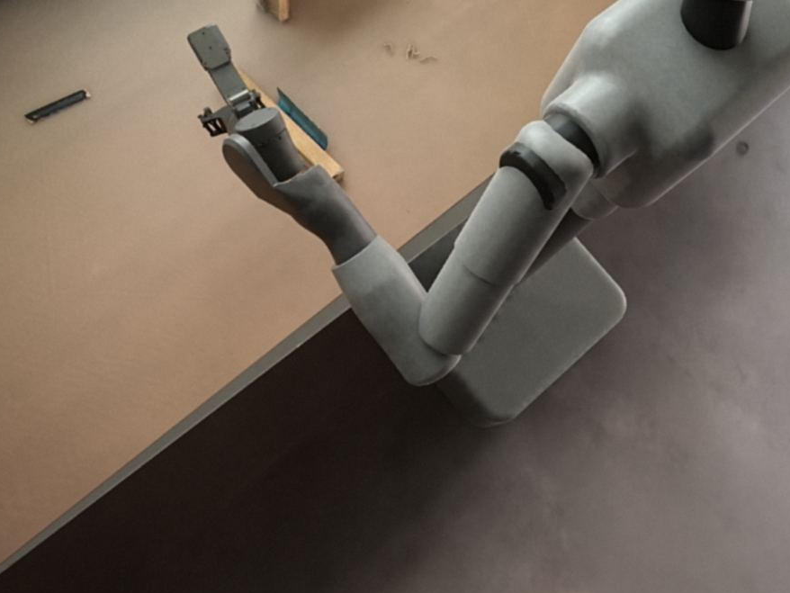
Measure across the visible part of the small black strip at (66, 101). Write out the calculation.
Real size ≈ 10.1 cm
Edge pixels: (27, 119), (88, 92)
Size in the image = √((88 − 27)² + (119 − 92)²) = 67 px
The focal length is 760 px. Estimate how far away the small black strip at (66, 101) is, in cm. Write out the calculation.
Distance = focal length × real size / size in the image = 760 × 10.1 / 67 = 114.6 cm
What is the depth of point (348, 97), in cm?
131.9
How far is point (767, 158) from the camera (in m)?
2.375
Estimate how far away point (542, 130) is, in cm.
79.8
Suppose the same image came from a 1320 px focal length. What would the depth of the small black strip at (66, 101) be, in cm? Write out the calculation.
Distance = focal length × real size / size in the image = 1320 × 10.1 / 67 = 199.0 cm
